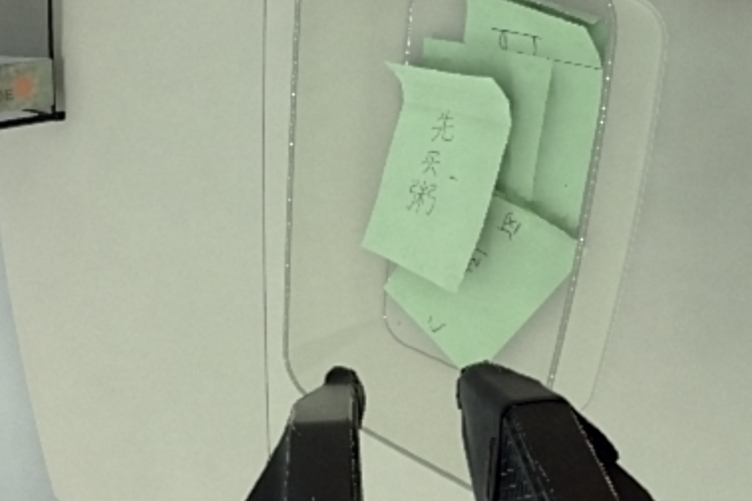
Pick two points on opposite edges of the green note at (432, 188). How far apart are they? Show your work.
Actual size ≈ 6.8 cm
Edge pixels: (419, 274), (451, 73)
Apparent size = √((451 − 419)² + (274 − 73)²) = 204 px
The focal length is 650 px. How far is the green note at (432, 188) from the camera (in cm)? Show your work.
Depth = focal length × actual size / apparent size = 650 × 6.8 / 204 = 21.7 cm
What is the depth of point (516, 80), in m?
0.196
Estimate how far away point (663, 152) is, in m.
0.178
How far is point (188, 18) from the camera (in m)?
0.311
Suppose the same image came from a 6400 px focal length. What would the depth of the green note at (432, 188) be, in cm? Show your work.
Depth = focal length × actual size / apparent size = 6400 × 6.8 / 204 = 213.3 cm
